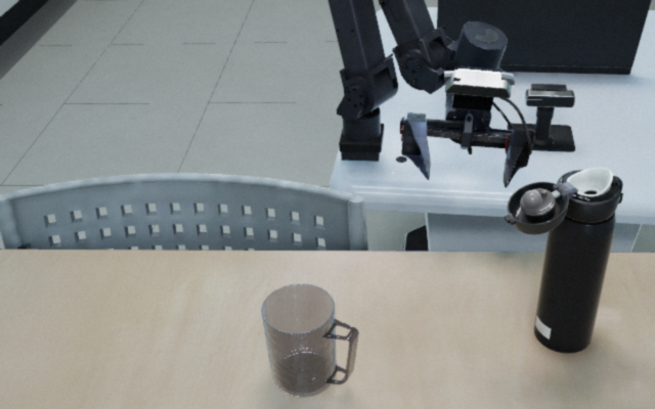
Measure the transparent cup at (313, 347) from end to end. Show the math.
Physical span ≈ 12.0 cm
Endpoints: (302, 283), (322, 392)
Span in the image = √((322 - 302)² + (392 - 283)²) = 111 px
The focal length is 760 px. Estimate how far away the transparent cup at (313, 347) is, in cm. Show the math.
Distance from the camera = focal length · physical span / span in the image = 760 · 12.0 / 111 = 82.2 cm
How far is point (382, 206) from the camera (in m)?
1.231
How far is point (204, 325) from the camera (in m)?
0.925
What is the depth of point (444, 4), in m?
1.429
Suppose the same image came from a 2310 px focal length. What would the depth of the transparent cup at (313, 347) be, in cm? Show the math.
Distance from the camera = focal length · physical span / span in the image = 2310 · 12.0 / 111 = 249.7 cm
